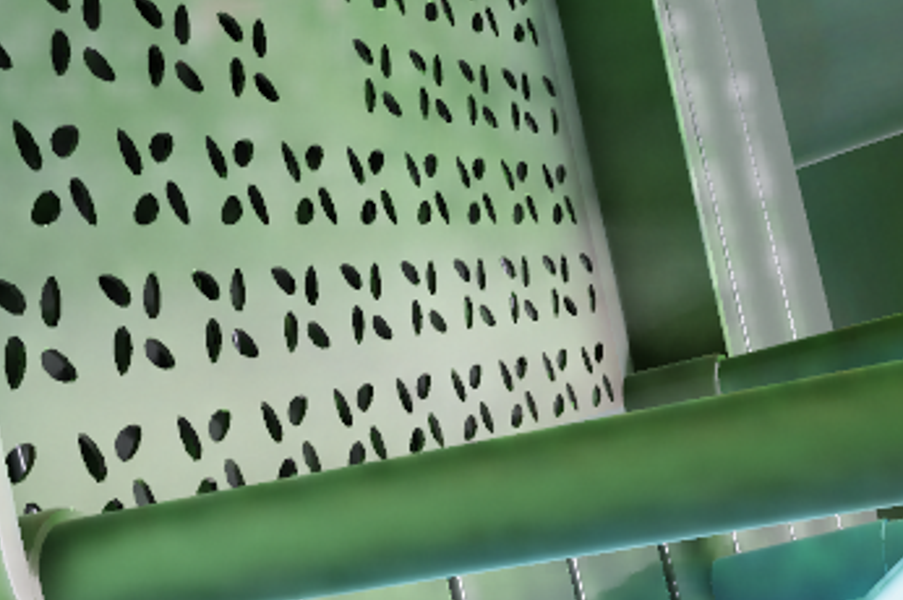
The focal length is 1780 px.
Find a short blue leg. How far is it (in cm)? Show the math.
Position in the image: (849, 570)
Opposite edges: (715, 596), (884, 555)
Span in the image = sqrt((884 - 715)^2 + (596 - 555)^2) = 174 px
Actual span: about 4.9 cm
Distance from the camera = focal length * actual span / span in the image = 1780 * 4.9 / 174 = 50.1 cm
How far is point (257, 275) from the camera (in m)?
0.29
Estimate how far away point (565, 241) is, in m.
0.42
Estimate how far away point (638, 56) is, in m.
0.44
